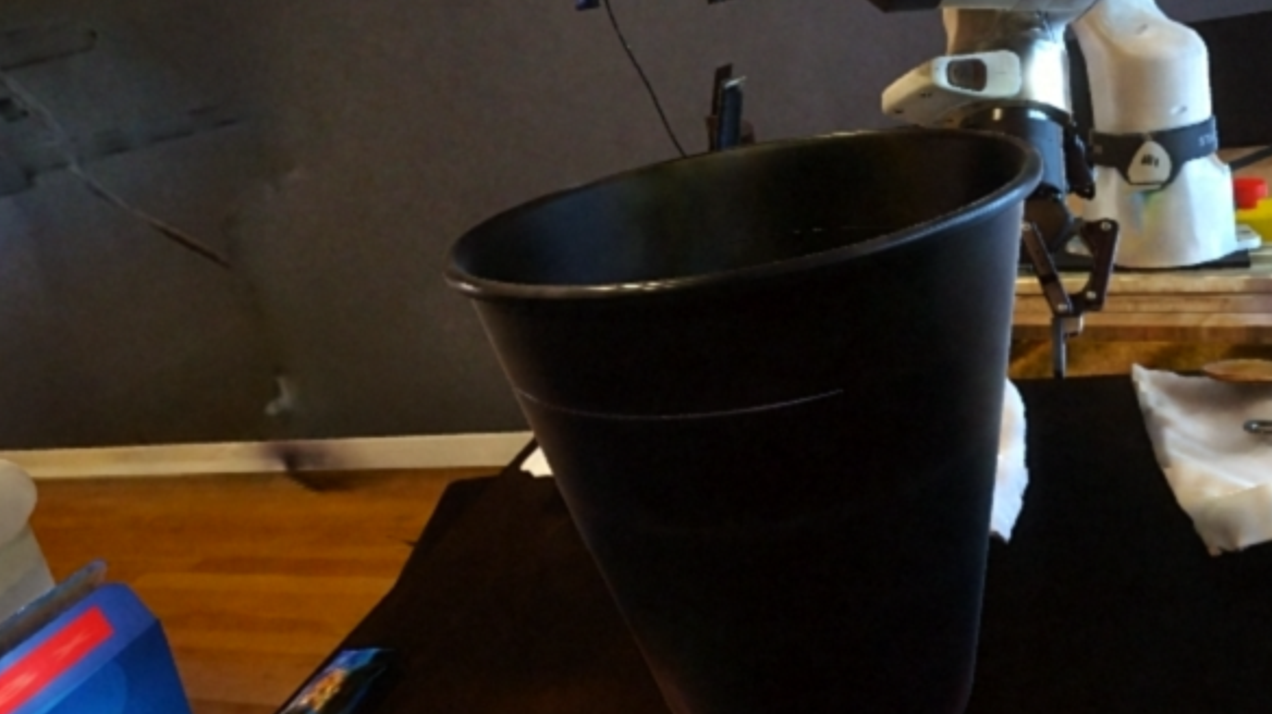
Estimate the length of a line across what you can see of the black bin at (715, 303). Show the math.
True size ≈ 20.4 cm
Edges: (522, 413), (995, 477)
Size in the image = √((995 − 522)² + (477 − 413)²) = 477 px
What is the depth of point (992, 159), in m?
0.42
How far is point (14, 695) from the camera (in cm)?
32.0
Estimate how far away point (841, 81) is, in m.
1.92
